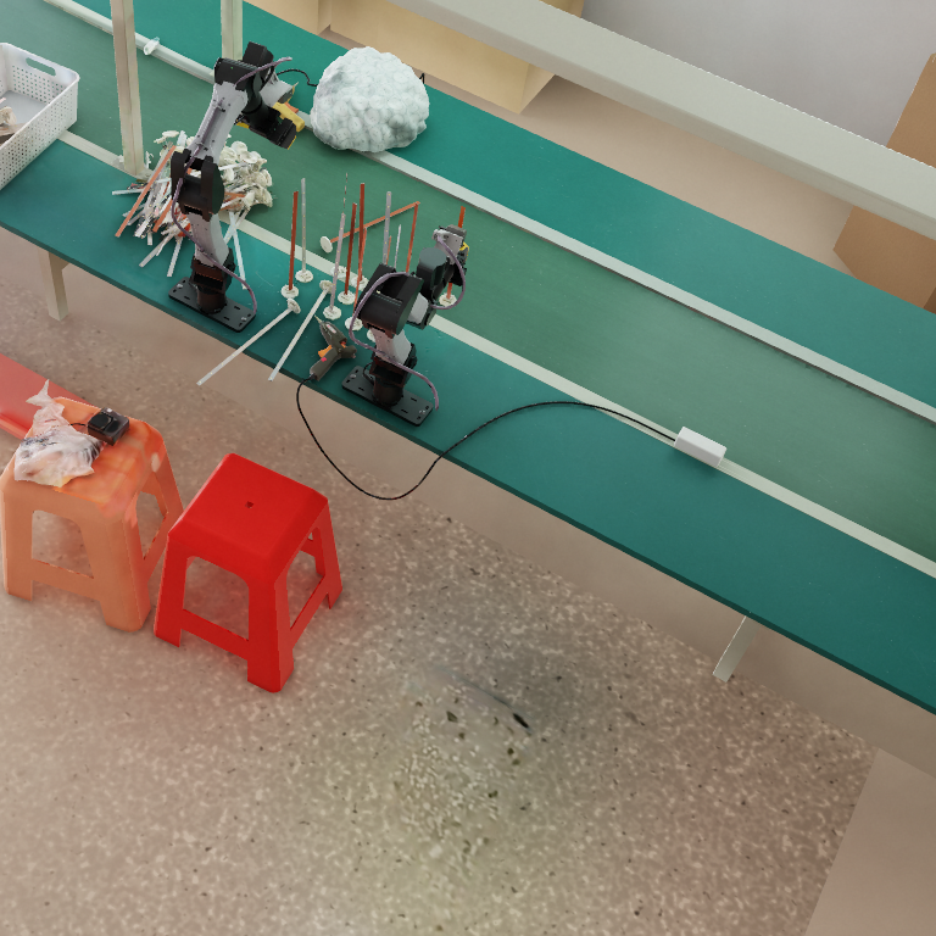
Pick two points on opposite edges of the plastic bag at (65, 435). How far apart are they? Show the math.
Physical size ≈ 17.5 cm
Endpoints: (33, 429), (107, 443)
Size in pixels = √((107 − 33)² + (443 − 429)²) = 75 px
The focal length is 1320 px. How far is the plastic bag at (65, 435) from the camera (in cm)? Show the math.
Depth = focal length × physical size ÷ size in pixels = 1320 × 17.5 ÷ 75 = 308.0 cm
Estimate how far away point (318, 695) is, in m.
3.23
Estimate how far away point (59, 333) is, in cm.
385.1
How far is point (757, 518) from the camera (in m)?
2.78
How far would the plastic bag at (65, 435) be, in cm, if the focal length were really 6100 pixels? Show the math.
Depth = focal length × physical size ÷ size in pixels = 6100 × 17.5 ÷ 75 = 1423.3 cm
